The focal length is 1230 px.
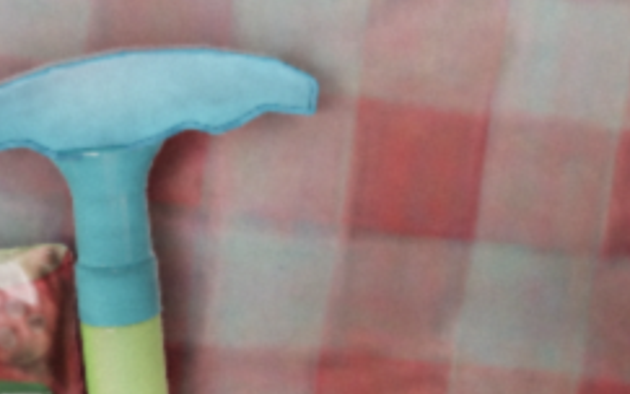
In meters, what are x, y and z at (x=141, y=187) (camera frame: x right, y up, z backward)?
(-0.037, 0.002, -0.263)

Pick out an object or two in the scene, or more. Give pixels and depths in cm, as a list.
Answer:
- green toy water pump [128, 115]: 26.0 cm

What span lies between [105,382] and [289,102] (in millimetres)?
72

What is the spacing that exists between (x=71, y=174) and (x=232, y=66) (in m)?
0.040

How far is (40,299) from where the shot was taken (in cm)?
27.3

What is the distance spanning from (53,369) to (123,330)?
0.80 inches

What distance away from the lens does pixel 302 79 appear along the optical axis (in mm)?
265

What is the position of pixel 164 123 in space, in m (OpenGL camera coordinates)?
(-0.032, 0.016, -0.262)

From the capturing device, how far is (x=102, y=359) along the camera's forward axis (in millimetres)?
266

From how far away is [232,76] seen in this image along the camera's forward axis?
262 millimetres

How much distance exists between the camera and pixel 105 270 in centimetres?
26.1

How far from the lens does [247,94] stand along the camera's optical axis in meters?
0.263

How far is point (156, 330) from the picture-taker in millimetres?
269

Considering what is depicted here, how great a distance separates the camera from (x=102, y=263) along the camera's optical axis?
0.262m

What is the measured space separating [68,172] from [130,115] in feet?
0.057
